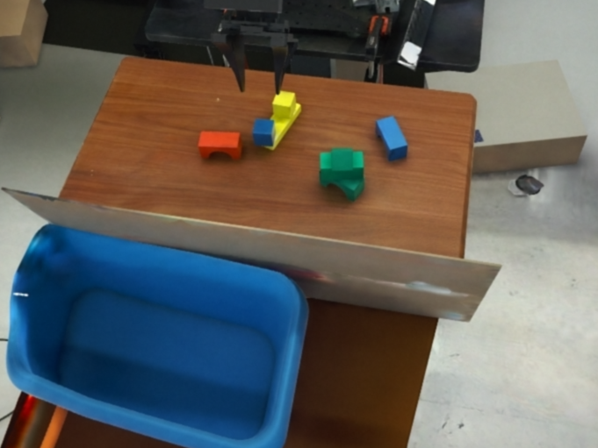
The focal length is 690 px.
estimated depth of the cardboard backdrop seen at (310,269) = 914 mm
viewer distance to the yellow cube seen at (284,107) = 1044 mm
the surface at (301,152) observed depth = 1049 mm
the surface at (116,103) distance from the yellow cube seen at (284,107) = 287 mm
the blue block seen at (262,137) depth value = 1022 mm
depth reading for the blue tub seen at (199,341) = 1037 mm
the surface at (72,0) distance from the long black strip seen at (399,48) = 1636 mm
